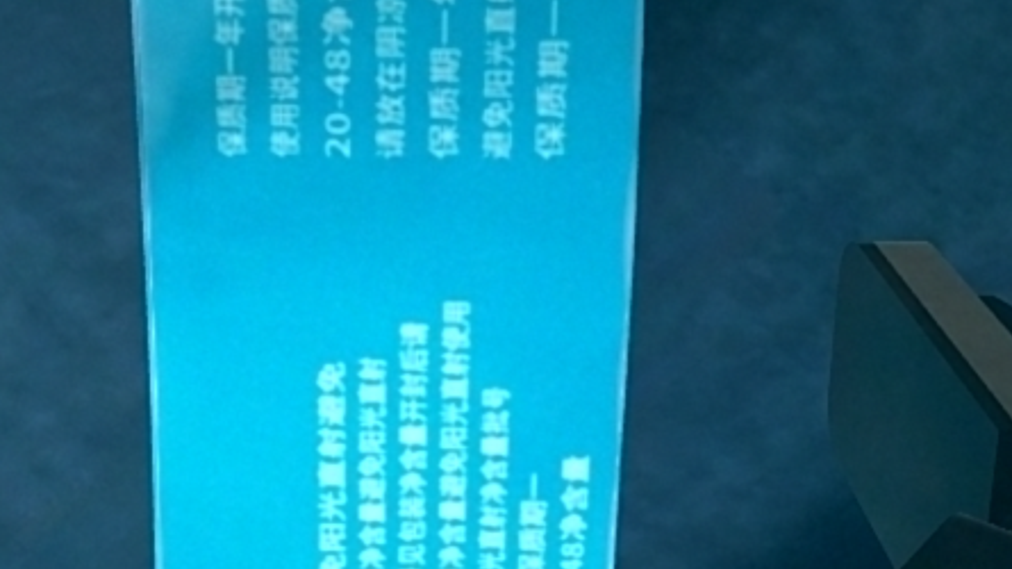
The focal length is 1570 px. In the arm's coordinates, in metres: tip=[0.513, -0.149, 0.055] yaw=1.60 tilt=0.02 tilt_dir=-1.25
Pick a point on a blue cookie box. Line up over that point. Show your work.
Blue cookie box: at (342, 92)
Spot straight below the gripper: (379, 264)
Offset right in the picture: about -0.003 m
Offset up in the picture: about 0.018 m
Picture right, in the arm's axes = (cos(yaw), sin(yaw)) = (cos(1.60), sin(1.60)) = (-0.029, 1.000)
Picture up, in the arm's axes = (-sin(yaw), cos(yaw)) = (-1.000, -0.029)
Move = offset right * picture right + offset up * picture up = -0.003 * (-0.029, 1.000) + 0.018 * (-1.000, -0.029) = (-0.018, -0.004) m
New position = tip + move = (0.513, -0.149) + (-0.018, -0.004) = (0.495, -0.153) m
Distance to move = sqrt((-0.018)^2 + (-0.004)^2) = 0.018 m
Lined up already (within 0.02 m)? 0.018 < 0.02, so yes
